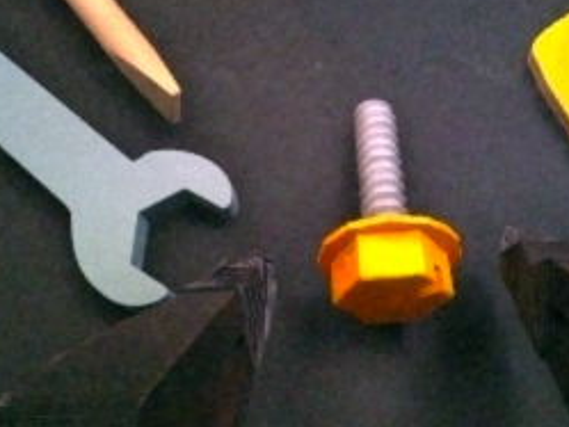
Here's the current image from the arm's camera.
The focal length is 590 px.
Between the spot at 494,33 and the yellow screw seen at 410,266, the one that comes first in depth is the yellow screw seen at 410,266.
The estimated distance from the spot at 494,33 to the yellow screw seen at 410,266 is 94 mm.
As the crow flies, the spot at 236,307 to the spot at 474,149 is 89 mm.
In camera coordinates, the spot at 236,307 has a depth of 116 mm.
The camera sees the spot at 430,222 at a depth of 128 mm.
